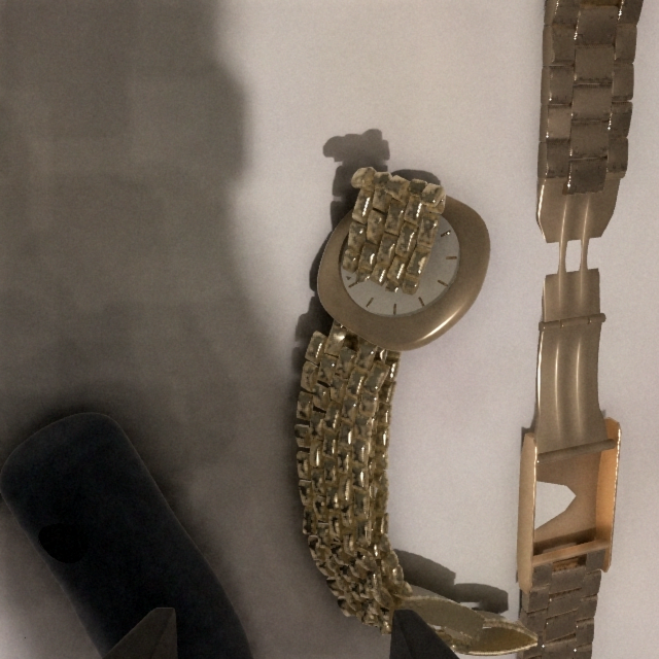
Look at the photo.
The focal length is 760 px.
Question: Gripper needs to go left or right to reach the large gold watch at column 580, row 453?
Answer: Right.

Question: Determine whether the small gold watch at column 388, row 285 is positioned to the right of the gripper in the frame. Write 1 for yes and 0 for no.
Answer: 1

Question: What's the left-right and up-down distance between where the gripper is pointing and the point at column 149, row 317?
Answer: Left by 27mm, up by 33mm.

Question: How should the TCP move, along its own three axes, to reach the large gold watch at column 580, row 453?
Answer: Right by 72mm, down by 13mm, forward by 76mm.

